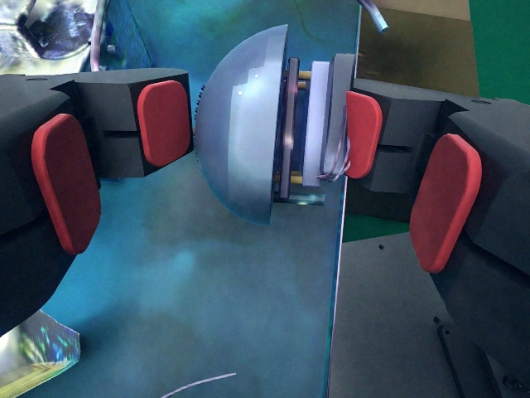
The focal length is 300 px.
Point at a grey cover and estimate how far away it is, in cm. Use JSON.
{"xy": [248, 135], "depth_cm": 11.6}
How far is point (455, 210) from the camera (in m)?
0.068
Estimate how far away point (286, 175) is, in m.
0.135
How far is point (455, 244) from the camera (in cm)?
7.0
